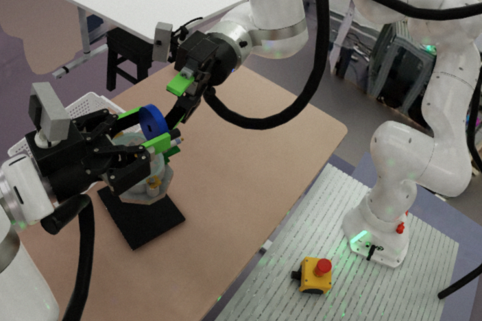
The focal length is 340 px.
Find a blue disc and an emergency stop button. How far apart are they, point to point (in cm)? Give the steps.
Blue disc: at (151, 114), depth ≈ 43.6 cm
Emergency stop button: at (313, 282), depth ≈ 78.2 cm
Gap across the image ≈ 45.7 cm
Depth gap = 78.2 - 43.6 = 34.6 cm
Straight-line distance = √(gap across the image² + depth gap²) = √(45.7² + 34.6²) = 57.3 cm
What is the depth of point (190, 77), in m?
0.468
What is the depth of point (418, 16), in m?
0.548
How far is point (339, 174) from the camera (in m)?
1.101
